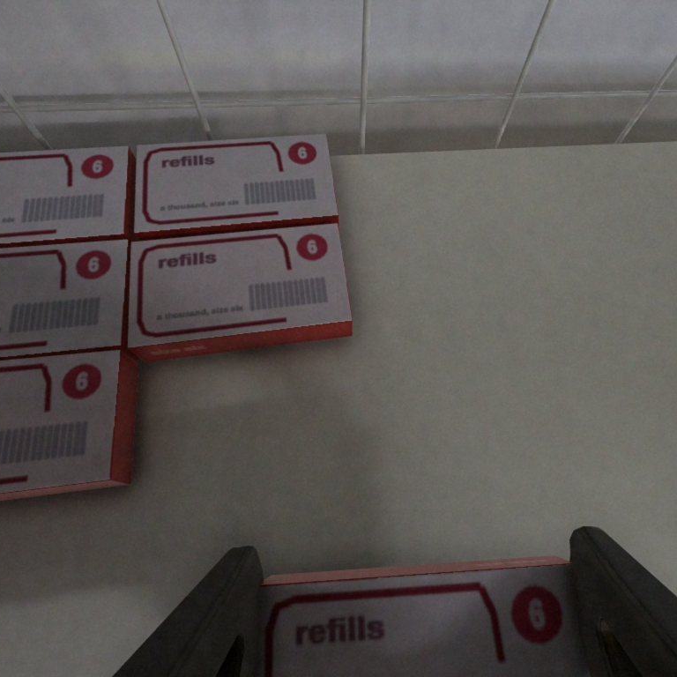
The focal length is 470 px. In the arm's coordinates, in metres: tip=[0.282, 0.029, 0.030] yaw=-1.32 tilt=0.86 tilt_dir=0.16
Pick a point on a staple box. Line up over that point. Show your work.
Staple box: at (18, 443)
Spot straight below the gripper: (396, 547)
Gap right in the image ≈ -0.100 m
Gap up in the image ≈ 0.030 m
Image right, in the arm's axes = (cos(yaw), sin(yaw)) = (cos(-1.32), sin(-1.32)) = (0.248, -0.969)
Image up, in the arm's axes = (-sin(yaw), cos(yaw)) = (0.969, 0.248)
Move = gap right * image right + gap up * image up = -0.100 * (0.248, -0.969) + 0.030 * (0.969, 0.248) = (0.004, 0.104) m
Goal = tip + move = (0.282, 0.029) + (0.004, 0.104) = (0.286, 0.133) m
Distance to move = sqrt(0.004^2 + 0.104^2) = 0.104 m
Lined up before the move (within 0.02 m)? 0.104 >= 0.02, so no
